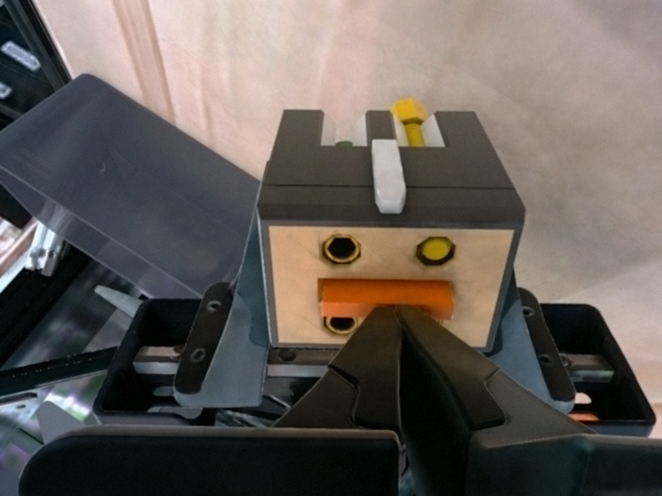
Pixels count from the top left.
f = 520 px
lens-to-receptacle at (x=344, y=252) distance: 11.3 centimetres
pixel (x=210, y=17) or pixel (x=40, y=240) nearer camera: pixel (x=210, y=17)
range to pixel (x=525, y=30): 14.5 centimetres
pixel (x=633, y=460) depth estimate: 3.6 centimetres
